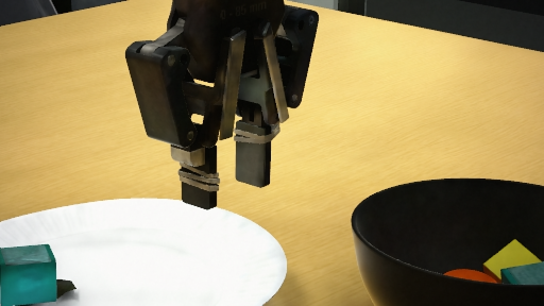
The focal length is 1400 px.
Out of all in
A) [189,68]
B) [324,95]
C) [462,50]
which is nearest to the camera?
[189,68]

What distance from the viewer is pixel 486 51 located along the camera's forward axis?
4.942ft

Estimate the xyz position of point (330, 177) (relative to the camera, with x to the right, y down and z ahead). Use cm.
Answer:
(4.6, 2.0, 109.8)

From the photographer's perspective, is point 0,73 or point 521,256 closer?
point 521,256

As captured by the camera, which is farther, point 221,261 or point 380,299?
point 221,261

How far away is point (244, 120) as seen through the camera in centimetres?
83.0

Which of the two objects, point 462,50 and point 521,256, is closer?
point 521,256

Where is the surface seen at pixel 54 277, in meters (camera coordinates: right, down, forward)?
(-0.132, 0.076, 0.849)

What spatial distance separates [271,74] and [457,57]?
70.8cm

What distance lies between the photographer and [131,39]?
1.506 m

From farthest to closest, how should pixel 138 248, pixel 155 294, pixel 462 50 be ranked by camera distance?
pixel 462 50
pixel 138 248
pixel 155 294

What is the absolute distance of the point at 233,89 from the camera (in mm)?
774

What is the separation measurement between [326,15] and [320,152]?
1.702ft

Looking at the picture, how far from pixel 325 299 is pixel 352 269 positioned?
53 mm

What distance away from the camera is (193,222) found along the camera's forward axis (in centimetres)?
94.7

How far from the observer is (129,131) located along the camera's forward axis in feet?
3.925

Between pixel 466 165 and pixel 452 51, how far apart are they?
38.4cm

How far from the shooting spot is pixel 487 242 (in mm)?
901

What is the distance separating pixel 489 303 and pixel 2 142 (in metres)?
0.538

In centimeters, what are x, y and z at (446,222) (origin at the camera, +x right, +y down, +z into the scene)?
(11.2, 4.5, 90.0)

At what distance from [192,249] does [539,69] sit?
0.625 m

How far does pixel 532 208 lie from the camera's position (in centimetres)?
89.4

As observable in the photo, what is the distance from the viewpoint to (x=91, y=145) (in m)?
1.157
